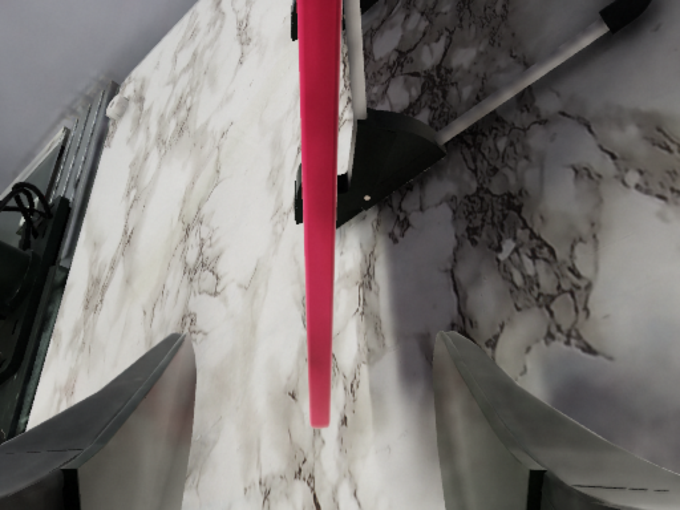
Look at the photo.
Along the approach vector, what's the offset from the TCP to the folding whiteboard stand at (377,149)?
about 5.2 in
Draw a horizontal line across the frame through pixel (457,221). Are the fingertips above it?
no
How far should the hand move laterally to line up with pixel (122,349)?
5.3 in to the left
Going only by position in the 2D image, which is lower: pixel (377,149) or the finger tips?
the finger tips
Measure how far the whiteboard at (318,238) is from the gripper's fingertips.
about 0.9 in
